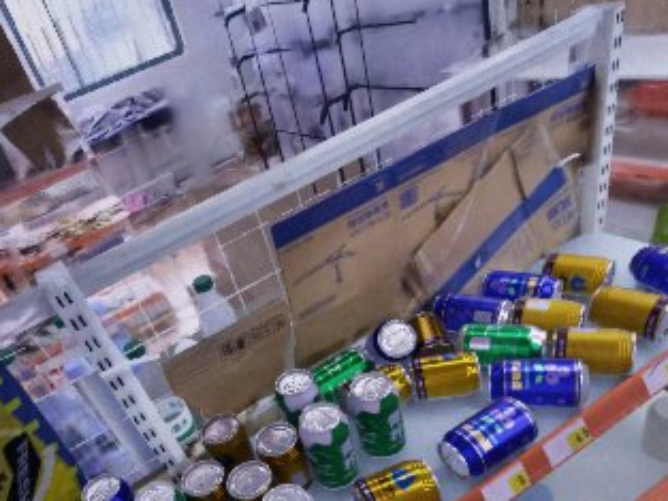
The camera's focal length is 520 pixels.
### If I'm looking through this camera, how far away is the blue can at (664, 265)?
89.7 centimeters.

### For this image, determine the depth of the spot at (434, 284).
93.4 centimeters.

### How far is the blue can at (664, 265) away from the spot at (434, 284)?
32.4 centimeters.

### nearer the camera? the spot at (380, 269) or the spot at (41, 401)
The spot at (41, 401).

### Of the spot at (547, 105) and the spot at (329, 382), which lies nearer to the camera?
The spot at (329, 382).

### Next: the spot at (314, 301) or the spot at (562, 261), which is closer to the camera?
The spot at (314, 301).

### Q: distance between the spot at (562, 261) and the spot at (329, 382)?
43.7 centimeters.

